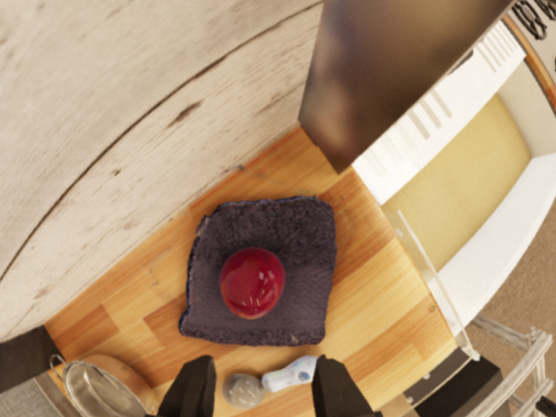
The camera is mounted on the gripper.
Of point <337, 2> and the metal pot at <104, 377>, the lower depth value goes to point <337, 2>.
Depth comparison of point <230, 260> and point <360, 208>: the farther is point <360, 208>.
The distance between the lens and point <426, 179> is 28.3 cm.
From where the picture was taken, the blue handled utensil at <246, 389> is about 16.0 cm away.
